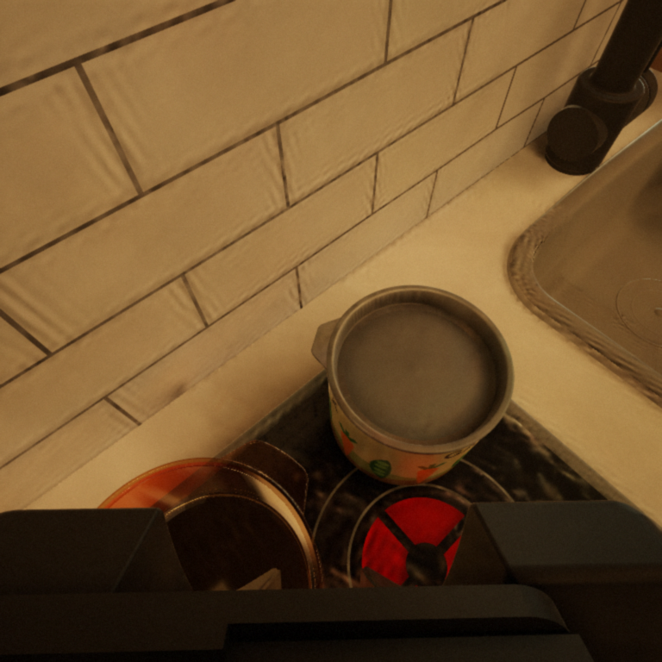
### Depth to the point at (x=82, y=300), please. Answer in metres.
0.137 m or so.

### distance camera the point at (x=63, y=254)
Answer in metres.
I'd say 0.122 m.

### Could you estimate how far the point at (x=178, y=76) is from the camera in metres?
About 0.112 m from the camera.

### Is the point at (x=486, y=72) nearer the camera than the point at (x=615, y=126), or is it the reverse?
The point at (x=486, y=72), it seems.

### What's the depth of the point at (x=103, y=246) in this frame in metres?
Roughly 0.129 m from the viewpoint.

